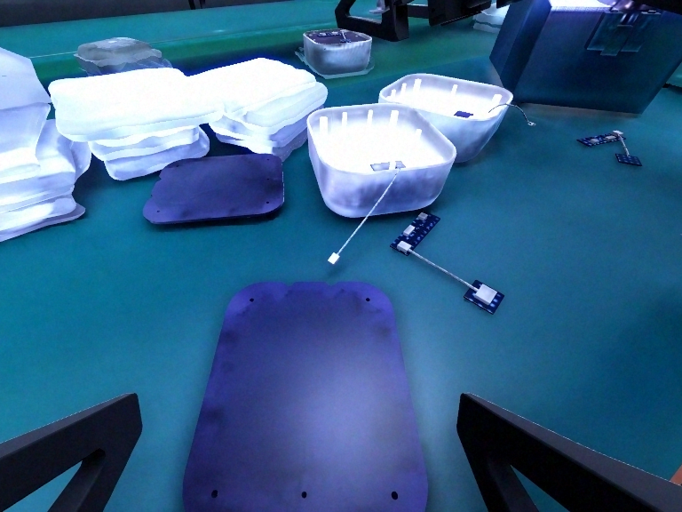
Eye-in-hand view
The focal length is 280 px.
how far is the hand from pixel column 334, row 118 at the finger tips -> 22.1 cm
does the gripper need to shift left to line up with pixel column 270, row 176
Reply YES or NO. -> YES
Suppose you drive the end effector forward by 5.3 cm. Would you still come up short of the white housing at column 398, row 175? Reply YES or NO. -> YES
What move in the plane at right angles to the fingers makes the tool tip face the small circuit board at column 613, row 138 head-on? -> right by 28.6 cm / up by 11.8 cm
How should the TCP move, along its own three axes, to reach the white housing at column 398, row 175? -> right by 5.4 cm / up by 7.7 cm / forward by 9.9 cm
